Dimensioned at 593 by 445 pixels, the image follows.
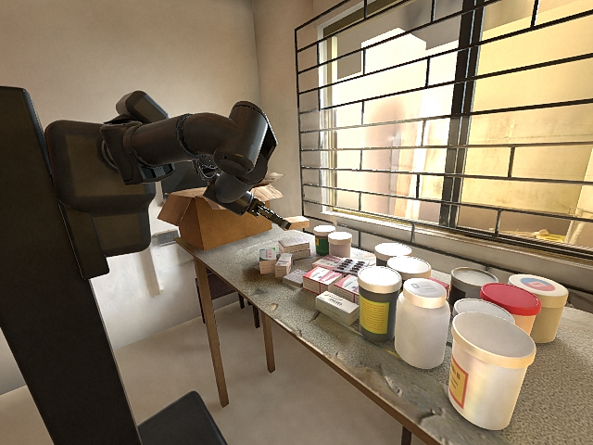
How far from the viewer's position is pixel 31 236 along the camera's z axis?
2.054 ft

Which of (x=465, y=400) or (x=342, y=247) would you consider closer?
(x=465, y=400)

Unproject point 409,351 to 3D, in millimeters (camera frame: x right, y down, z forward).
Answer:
(200, 228, 430)

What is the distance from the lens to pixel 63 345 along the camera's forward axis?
2.308 ft

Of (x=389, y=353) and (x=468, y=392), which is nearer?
(x=468, y=392)

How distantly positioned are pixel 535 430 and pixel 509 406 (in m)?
0.065

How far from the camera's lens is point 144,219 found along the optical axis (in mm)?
765

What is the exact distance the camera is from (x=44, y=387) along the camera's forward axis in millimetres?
694

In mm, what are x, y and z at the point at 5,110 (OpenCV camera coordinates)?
(-635, -244, 566)

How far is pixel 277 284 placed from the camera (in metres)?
0.746

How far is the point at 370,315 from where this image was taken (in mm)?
483

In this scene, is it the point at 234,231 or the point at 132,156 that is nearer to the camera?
the point at 132,156

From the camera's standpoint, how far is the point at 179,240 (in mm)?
1189

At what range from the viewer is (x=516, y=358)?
288 millimetres

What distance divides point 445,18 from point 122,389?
6.236 ft

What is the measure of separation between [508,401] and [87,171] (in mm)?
922

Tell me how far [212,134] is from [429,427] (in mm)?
562
